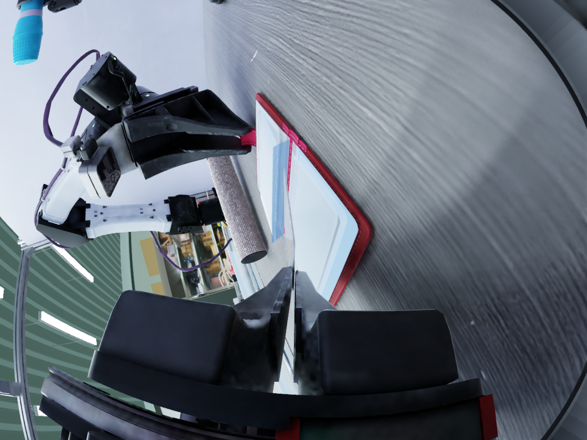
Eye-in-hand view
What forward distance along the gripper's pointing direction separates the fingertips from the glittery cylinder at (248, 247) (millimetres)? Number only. 119
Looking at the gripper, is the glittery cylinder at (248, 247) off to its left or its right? left
